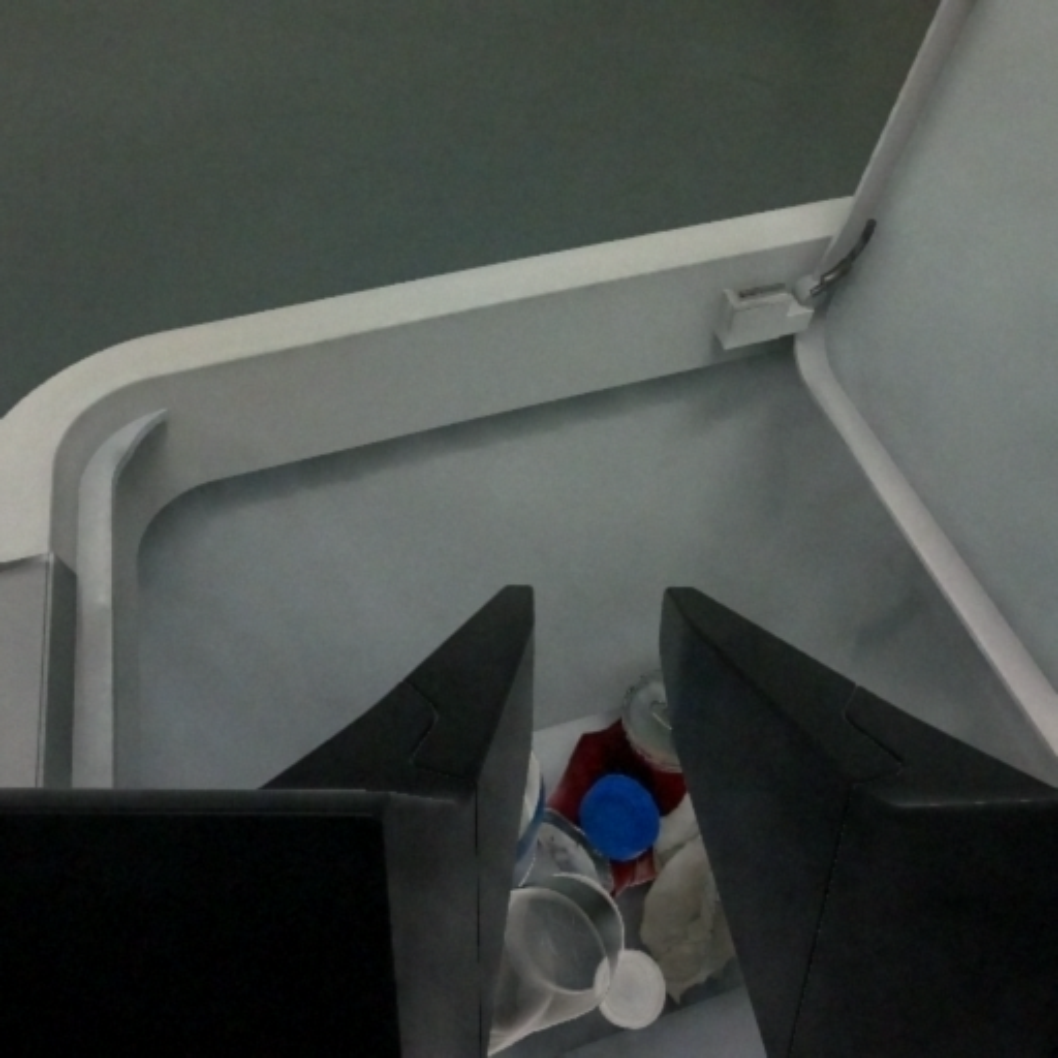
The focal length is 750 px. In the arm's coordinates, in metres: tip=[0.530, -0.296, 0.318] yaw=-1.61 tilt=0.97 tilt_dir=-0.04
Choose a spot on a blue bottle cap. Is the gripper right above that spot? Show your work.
Blue bottle cap: pixel (635, 819)
Spot straight below the gripper: (545, 883)
Error right in the image ≈ 0.048 m
Error up in the image ≈ 0.035 m
Image right, in the arm's axes = (cos(yaw), sin(yaw)) = (cos(-1.61), sin(-1.61)) = (-0.039, -0.999)
Image up, in the arm's axes = (-sin(yaw), cos(yaw)) = (0.999, -0.039)
Move = error right * image right + error up * image up = 0.048 * (-0.039, -0.999) + 0.035 * (0.999, -0.039) = (0.033, -0.049) m
Goal = tip + move = (0.530, -0.296) + (0.033, -0.049) = (0.563, -0.345) m
Length of the move = sqrt(0.033^2 + (-0.049)^2) = 0.059 m
Lined up (within 0.02 m)? 0.059 >= 0.02, so no
